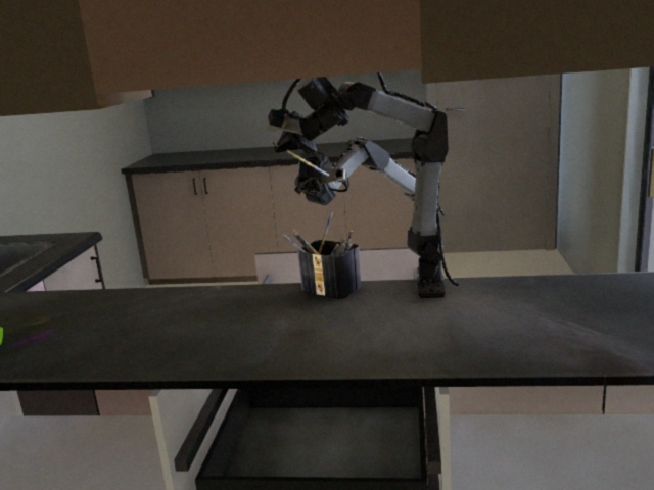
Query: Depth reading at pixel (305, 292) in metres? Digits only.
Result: 1.76
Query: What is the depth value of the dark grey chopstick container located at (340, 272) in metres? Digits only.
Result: 1.67
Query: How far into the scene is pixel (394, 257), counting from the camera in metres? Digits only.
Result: 2.23
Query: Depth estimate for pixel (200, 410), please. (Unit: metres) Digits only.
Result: 1.64
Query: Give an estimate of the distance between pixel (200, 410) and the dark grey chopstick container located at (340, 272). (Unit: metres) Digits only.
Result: 0.52
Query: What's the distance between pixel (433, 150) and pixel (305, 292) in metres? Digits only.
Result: 0.53
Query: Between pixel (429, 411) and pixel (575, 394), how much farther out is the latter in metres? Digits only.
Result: 0.27
